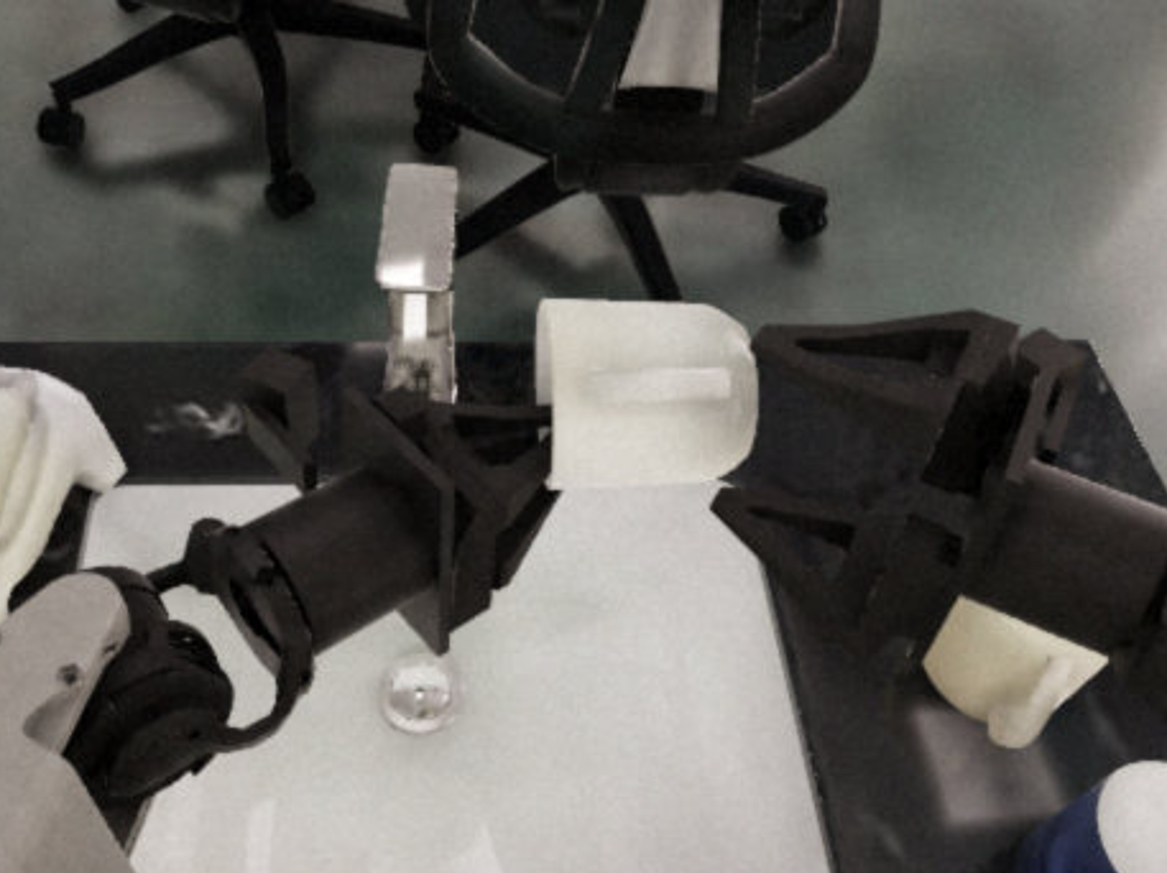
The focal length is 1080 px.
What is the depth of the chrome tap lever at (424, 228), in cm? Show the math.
Actual size ≈ 3.9 cm
Opposite edges: (383, 224), (454, 231)
Size in pixels = √((454 − 383)² + (231 − 224)²) = 71 px
Distance = focal length × actual size ÷ size in pixels = 1080 × 3.9 ÷ 71 = 59.3 cm
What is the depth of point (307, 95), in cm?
181.4
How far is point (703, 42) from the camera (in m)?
1.077
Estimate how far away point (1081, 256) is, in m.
1.681
